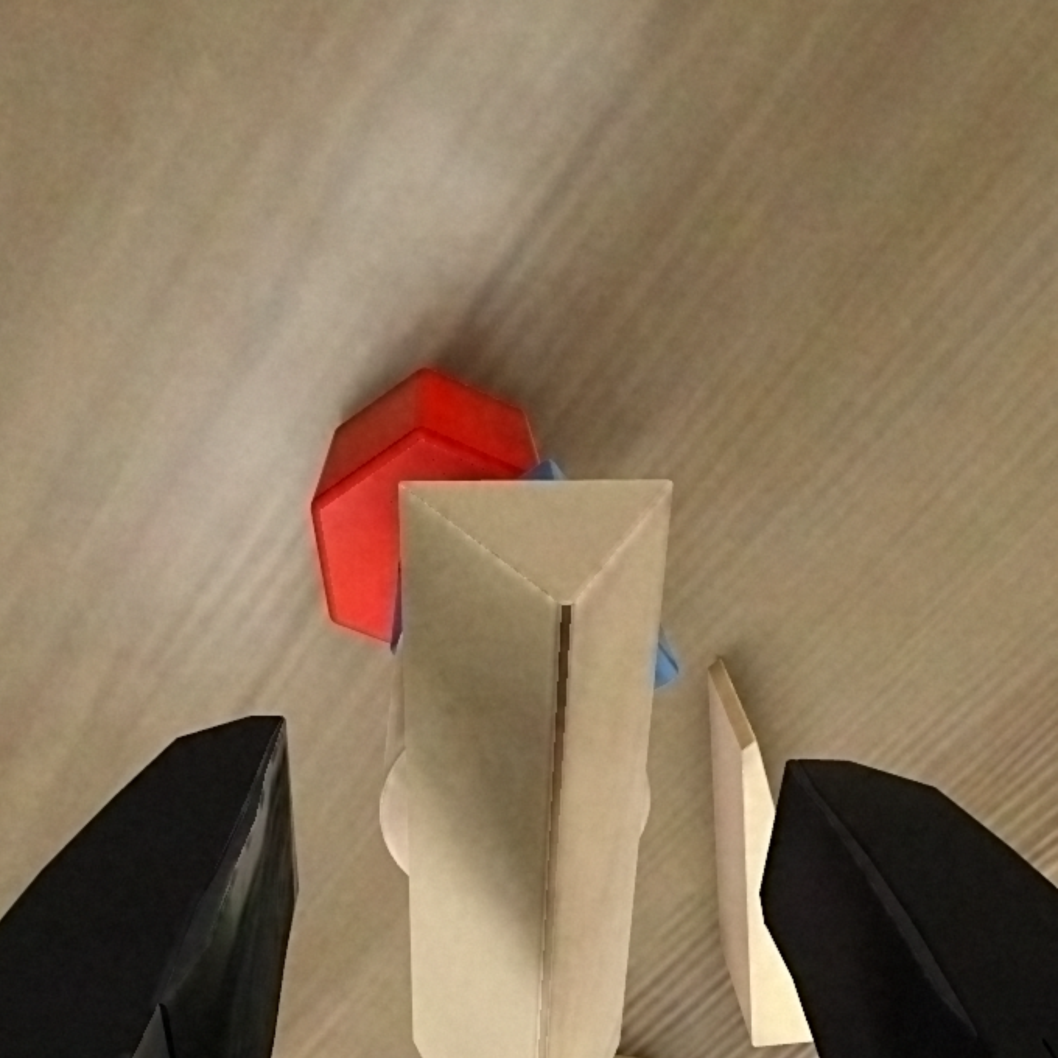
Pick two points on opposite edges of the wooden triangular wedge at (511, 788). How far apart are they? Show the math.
Physical span ≈ 2.5 cm
Opposite edges: (407, 788), (643, 788)
Apparent span = 643 - 407 = 236 px
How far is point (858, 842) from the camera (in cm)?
8.2
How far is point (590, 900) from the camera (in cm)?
8.7
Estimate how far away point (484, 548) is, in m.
0.074
